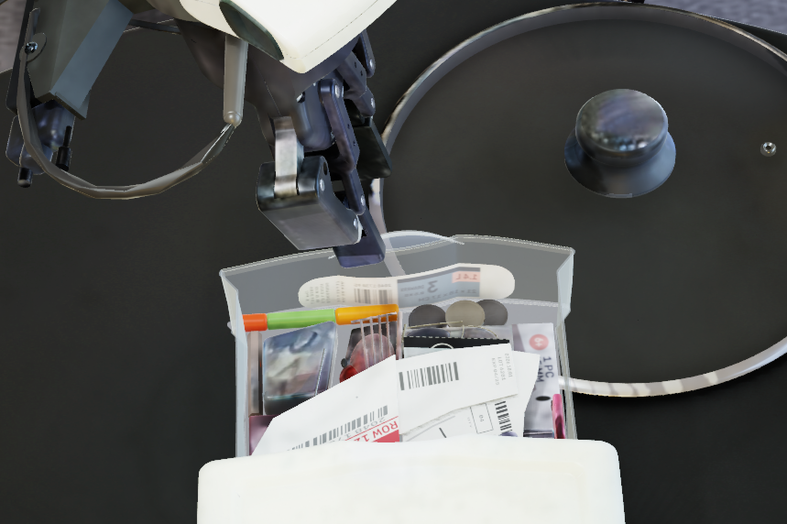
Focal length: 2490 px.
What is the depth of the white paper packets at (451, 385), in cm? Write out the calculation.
True size ≈ 5.5 cm
Edges: (397, 398), (514, 372)
Size in pixels = √((514 - 397)² + (398 - 372)²) = 120 px
Distance from the camera = focal length · true size / size in pixels = 2490 · 5.5 / 120 = 114.1 cm
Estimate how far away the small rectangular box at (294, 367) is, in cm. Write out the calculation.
True size ≈ 3.3 cm
Edges: (263, 367), (334, 367)
Size in pixels = 334 - 263 = 71 px
Distance from the camera = focal length · true size / size in pixels = 2490 · 3.3 / 71 = 115.7 cm
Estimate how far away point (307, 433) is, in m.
1.118
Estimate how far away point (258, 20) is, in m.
0.936
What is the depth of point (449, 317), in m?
1.172
